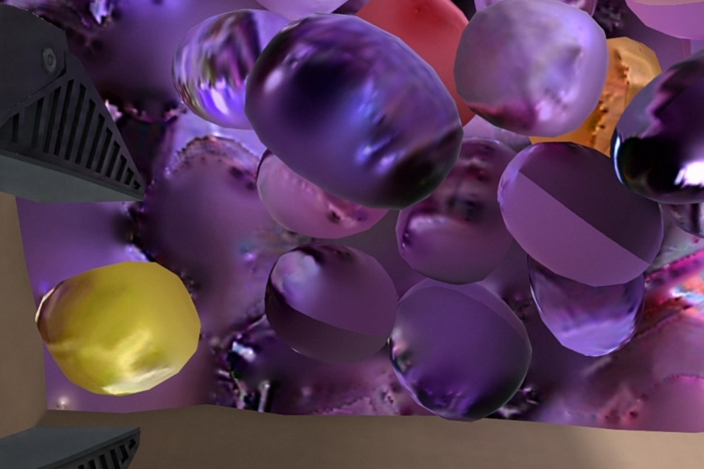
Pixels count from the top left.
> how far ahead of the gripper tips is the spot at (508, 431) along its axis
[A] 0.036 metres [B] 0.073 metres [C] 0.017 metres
B
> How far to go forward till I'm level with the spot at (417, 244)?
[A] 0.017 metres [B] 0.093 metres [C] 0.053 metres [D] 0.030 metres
D
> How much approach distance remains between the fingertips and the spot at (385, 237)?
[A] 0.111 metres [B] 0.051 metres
B
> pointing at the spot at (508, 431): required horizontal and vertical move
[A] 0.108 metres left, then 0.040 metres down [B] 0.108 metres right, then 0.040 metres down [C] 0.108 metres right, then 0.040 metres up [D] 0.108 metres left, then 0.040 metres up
B
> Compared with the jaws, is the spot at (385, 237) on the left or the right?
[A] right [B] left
A
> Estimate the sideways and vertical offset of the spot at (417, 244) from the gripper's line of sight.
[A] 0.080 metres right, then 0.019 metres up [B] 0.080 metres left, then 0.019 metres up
A
